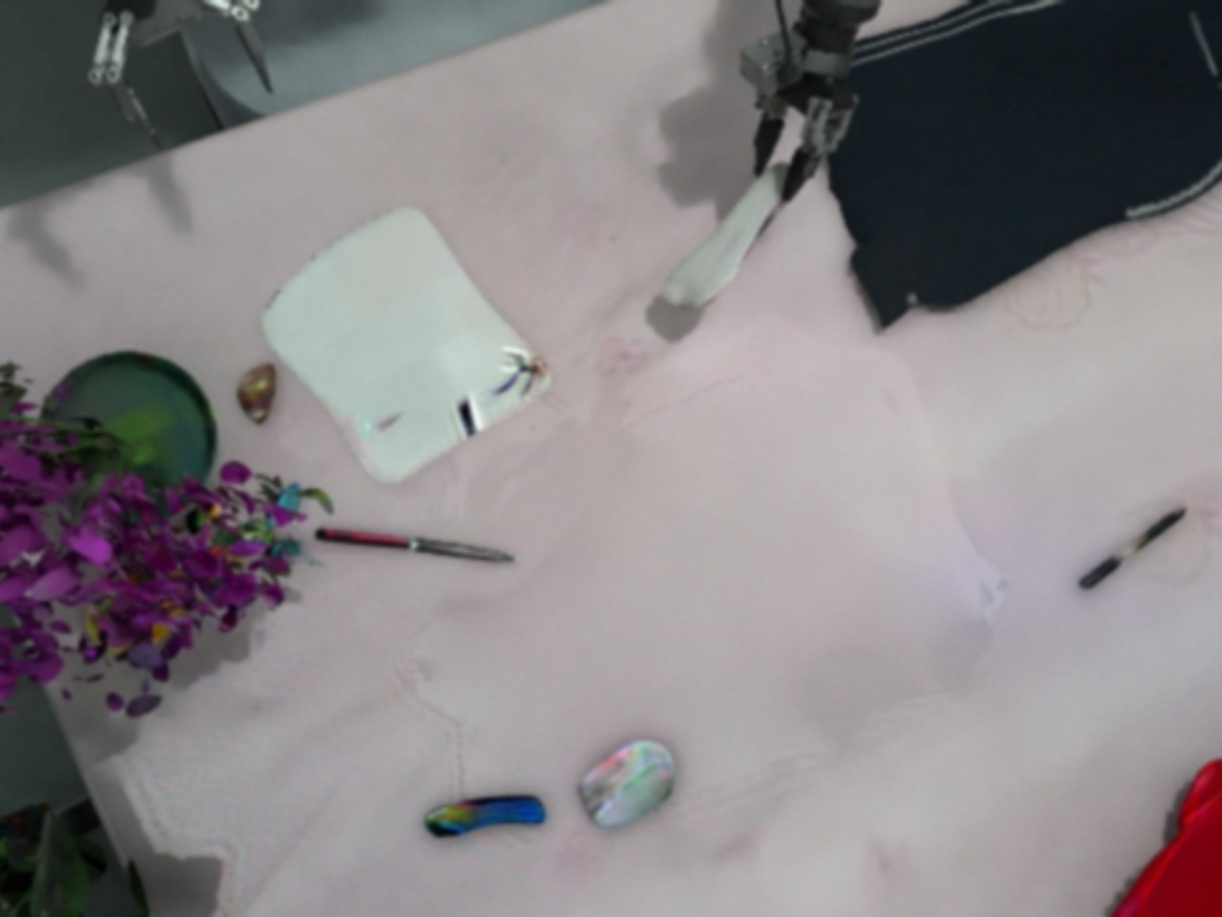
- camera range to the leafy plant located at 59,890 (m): 1.25
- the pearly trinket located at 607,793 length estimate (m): 0.10
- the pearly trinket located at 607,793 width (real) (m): 0.07
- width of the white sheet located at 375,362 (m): 0.20
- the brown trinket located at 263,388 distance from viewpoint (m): 1.40
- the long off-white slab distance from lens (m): 1.35
